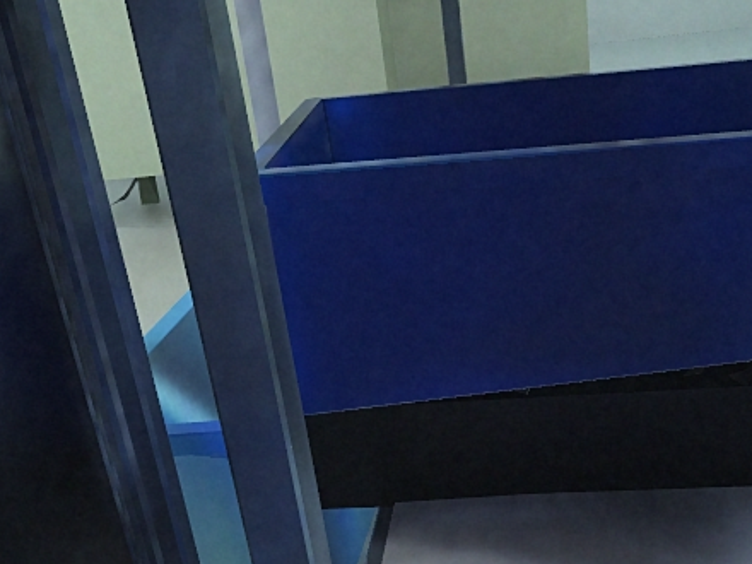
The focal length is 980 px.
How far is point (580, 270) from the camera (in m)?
0.53
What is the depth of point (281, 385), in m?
0.43
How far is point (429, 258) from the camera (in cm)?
53.1
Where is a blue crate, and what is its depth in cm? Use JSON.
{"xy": [583, 274], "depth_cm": 53.0}
